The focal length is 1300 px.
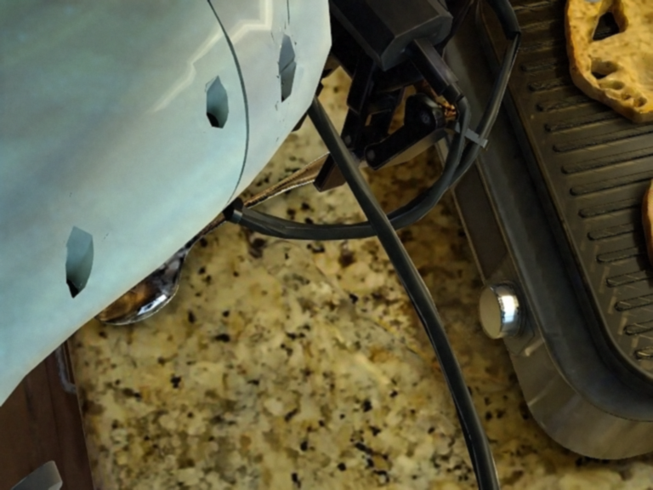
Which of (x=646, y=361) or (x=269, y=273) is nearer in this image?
(x=646, y=361)

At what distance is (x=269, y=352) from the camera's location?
77.0 centimetres

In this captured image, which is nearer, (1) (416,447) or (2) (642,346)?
(2) (642,346)

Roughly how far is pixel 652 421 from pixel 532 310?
86 millimetres

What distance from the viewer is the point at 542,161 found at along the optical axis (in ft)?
2.364

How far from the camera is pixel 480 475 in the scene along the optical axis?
384mm

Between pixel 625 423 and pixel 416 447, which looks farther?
pixel 416 447

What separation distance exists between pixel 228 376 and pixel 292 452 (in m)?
0.060

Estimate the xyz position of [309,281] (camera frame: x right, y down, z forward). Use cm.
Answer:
(-1.0, 2.2, 79.1)

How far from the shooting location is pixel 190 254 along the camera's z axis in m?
0.798

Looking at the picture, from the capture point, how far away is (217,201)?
0.328 m

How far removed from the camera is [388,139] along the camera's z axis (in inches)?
27.42

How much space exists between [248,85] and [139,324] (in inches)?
18.79

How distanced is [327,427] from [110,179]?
19.10 inches

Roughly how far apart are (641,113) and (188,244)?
276mm

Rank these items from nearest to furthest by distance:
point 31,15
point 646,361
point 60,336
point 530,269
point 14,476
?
point 31,15
point 60,336
point 646,361
point 530,269
point 14,476

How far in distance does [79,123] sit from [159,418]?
1.625ft

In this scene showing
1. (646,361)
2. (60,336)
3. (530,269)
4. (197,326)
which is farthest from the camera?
(197,326)

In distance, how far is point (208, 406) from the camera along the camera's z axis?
29.73 inches

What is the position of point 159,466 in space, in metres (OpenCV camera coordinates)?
(-0.095, 0.126, 0.739)

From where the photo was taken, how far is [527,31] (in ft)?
2.493

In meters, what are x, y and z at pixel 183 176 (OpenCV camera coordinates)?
(-0.033, -0.016, 0.303)

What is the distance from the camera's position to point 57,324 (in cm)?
29.2
